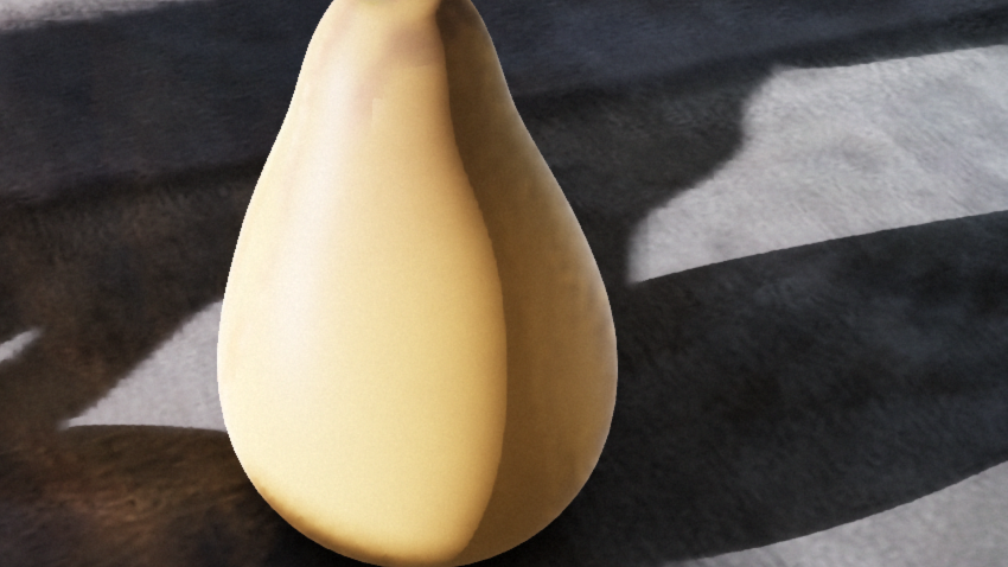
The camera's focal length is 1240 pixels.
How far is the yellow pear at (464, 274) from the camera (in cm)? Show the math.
Physical size ≈ 6.5 cm
Opposite edges: (230, 274), (599, 274)
Apparent size = 599 − 230 = 369 px
Distance = focal length × physical size / apparent size = 1240 × 6.5 / 369 = 21.8 cm
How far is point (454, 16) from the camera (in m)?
0.20
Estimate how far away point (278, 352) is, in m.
0.21
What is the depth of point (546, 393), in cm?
21.0
